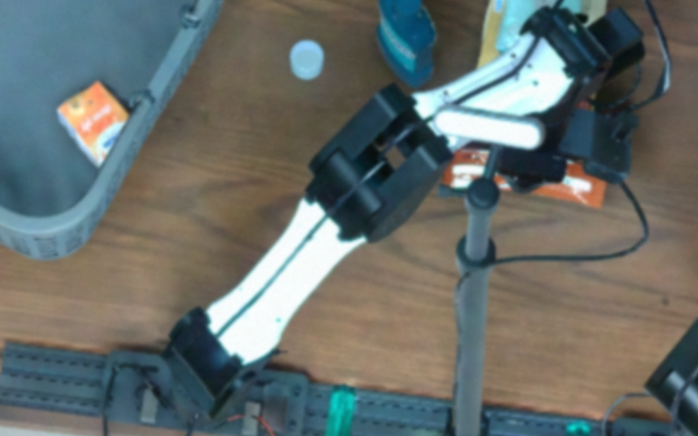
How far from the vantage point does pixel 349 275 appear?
4385 mm

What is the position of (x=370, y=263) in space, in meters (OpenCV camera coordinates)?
(0.021, 0.045, 4.389)

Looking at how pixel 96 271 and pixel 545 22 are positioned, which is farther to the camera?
pixel 96 271

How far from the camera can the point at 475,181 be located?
347.6 cm

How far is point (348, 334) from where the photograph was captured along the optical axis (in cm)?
436.7

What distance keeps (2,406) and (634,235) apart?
0.65 metres

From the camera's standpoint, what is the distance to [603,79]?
417.2 centimetres

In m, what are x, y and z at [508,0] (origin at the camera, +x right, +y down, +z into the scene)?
(0.160, -0.218, 4.414)

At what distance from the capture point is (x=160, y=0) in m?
4.44

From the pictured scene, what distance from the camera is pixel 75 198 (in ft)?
14.36

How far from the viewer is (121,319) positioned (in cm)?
437.0

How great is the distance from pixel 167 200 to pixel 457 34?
1.115ft

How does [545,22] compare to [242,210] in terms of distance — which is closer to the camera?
[545,22]

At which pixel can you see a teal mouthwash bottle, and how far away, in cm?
(414,33), 431.5 cm

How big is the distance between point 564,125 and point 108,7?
1.645ft

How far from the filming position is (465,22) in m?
4.46

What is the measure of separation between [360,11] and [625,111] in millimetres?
325

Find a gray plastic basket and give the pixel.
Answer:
(5, 150)

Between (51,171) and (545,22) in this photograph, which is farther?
(51,171)
